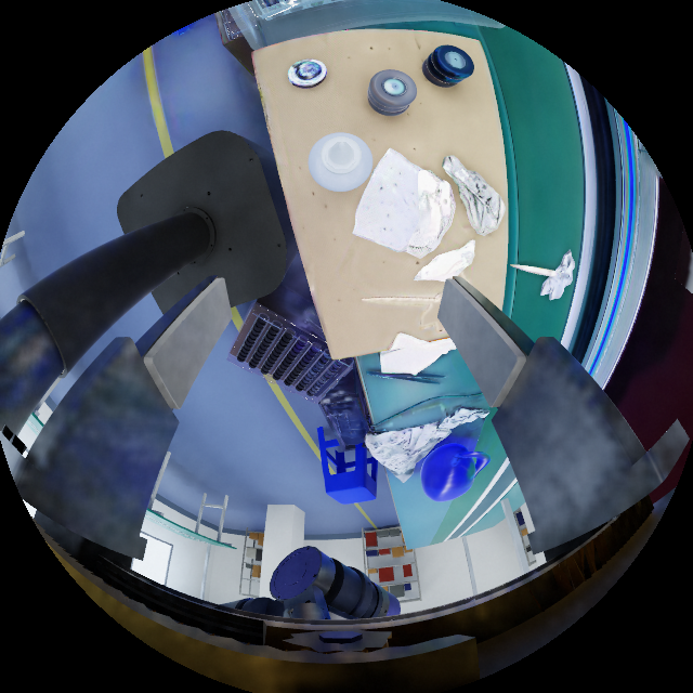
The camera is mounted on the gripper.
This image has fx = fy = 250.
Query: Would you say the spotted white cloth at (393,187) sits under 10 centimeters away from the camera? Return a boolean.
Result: false
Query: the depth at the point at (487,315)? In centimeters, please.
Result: It's 6.2 centimeters away.
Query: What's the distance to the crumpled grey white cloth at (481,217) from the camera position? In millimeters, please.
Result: I'd say 233 millimeters.
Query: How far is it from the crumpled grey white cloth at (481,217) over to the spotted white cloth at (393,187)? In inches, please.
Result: Somewhere around 4.3 inches.
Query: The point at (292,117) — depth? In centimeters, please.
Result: The camera is 17.3 centimeters from the point at (292,117).
